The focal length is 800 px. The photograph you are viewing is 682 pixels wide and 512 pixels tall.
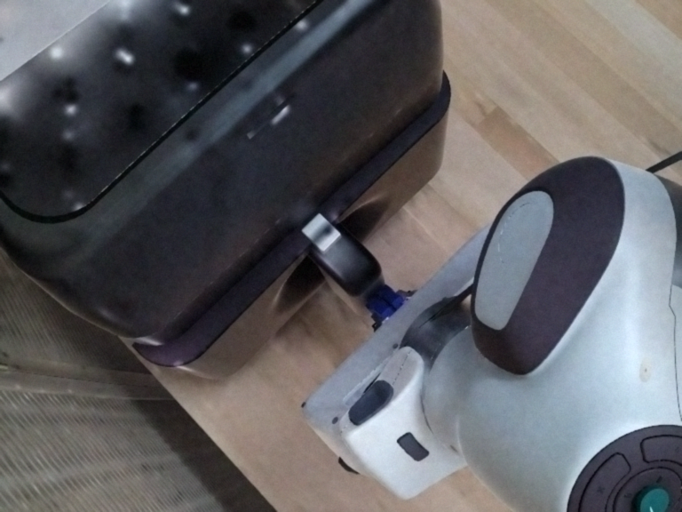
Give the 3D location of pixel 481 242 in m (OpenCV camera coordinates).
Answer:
(0.097, -0.009, 0.552)

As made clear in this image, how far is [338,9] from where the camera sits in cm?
42.5

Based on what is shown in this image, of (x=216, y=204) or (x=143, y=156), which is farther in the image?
(x=216, y=204)

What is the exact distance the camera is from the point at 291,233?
56.3 centimetres

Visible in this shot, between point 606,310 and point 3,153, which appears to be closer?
point 606,310

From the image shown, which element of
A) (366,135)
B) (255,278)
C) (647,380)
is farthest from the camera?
(255,278)

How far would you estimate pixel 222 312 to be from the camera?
1.821 feet

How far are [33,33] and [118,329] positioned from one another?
0.174 m

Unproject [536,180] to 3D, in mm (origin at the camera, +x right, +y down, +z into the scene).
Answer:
(96, -37, 392)

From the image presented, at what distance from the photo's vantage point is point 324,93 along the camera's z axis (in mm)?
448

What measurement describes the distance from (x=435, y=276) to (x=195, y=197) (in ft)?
0.640

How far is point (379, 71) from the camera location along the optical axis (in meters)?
0.467

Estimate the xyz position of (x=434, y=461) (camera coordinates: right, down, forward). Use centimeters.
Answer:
(5.5, 12.1, 47.3)

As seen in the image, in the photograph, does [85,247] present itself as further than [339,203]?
No

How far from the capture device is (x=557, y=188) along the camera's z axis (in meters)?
0.371

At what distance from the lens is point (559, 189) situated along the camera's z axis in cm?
37.0

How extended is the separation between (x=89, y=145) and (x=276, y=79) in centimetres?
10.4

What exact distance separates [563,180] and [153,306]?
24.6 cm

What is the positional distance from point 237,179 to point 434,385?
15.7 cm

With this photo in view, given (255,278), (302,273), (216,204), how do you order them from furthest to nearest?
(302,273), (255,278), (216,204)

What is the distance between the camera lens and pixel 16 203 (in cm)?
41.4

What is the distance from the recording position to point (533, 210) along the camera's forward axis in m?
0.380

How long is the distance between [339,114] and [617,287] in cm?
19.6
